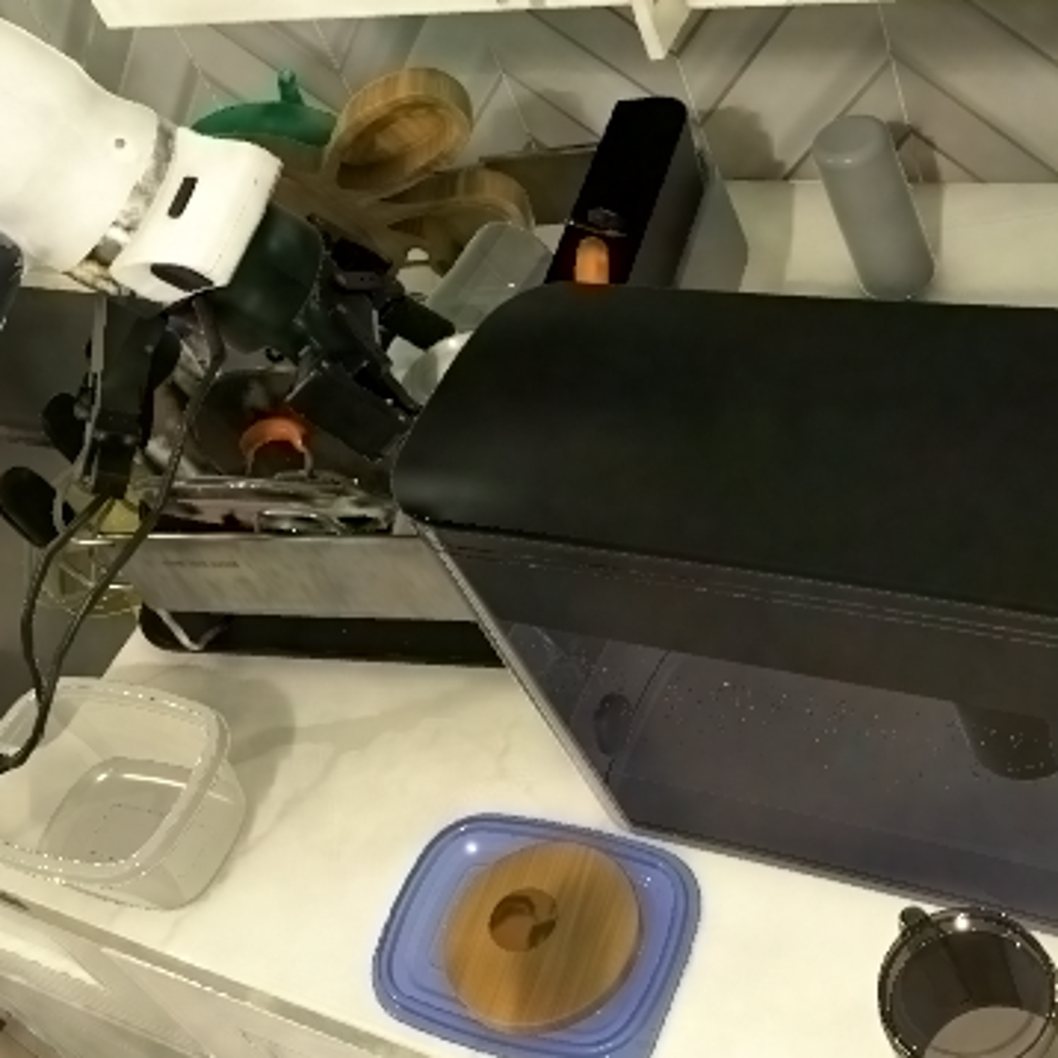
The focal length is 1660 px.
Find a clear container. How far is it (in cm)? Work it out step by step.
Pixel: (104, 826)
Endpoints: (72, 888), (139, 685)
Size in pixels = √((139 − 72)² + (888 − 685)²) = 214 px
Real size ≈ 11.8 cm
Depth = focal length × real size / size in pixels = 1660 × 11.8 / 214 = 91.5 cm
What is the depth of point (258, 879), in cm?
89.7
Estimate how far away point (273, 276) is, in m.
0.796
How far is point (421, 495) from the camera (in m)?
0.665
